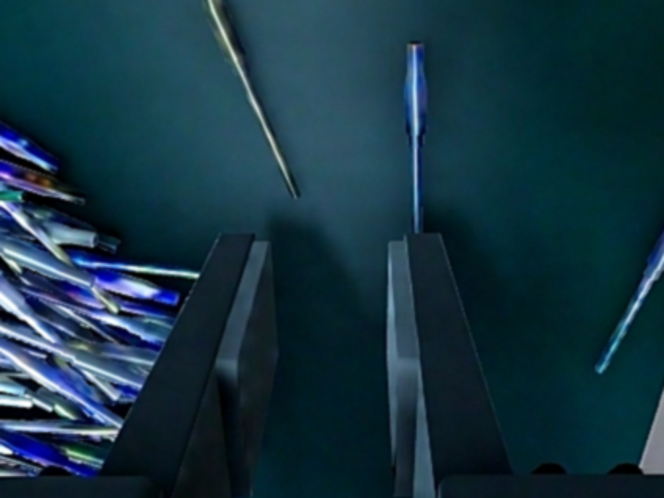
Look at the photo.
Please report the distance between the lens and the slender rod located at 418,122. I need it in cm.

13.2 centimeters.

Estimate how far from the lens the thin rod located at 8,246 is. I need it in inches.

5.5 inches.

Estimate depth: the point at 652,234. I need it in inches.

5.8 inches.

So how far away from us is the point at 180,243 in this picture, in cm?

15.4 centimeters.

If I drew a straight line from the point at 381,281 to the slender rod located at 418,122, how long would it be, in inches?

1.6 inches.

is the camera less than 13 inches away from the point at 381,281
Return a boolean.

True

